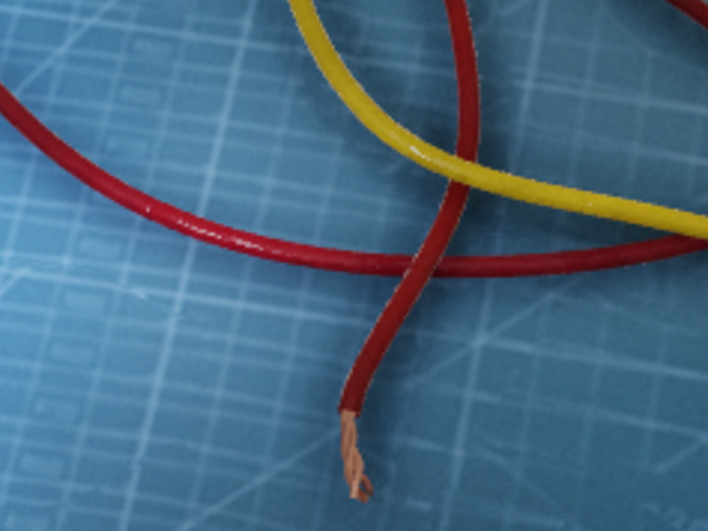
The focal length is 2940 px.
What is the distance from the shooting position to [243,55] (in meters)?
0.513

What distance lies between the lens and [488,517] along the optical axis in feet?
1.546

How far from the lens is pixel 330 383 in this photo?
48.3cm

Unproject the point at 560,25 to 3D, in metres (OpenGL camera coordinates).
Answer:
(0.036, 0.042, -0.514)

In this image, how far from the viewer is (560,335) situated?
19.13 inches

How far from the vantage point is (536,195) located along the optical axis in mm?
488

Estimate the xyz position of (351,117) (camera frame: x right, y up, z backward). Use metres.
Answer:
(-0.001, 0.025, -0.507)

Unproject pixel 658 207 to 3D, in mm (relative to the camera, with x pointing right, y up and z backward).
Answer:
(51, 10, -488)

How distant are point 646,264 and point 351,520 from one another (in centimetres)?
6.7

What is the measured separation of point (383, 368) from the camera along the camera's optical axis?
1.589 feet

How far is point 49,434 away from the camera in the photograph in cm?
48.1

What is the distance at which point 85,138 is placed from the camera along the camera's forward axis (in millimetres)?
506

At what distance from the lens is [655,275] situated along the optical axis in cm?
49.1
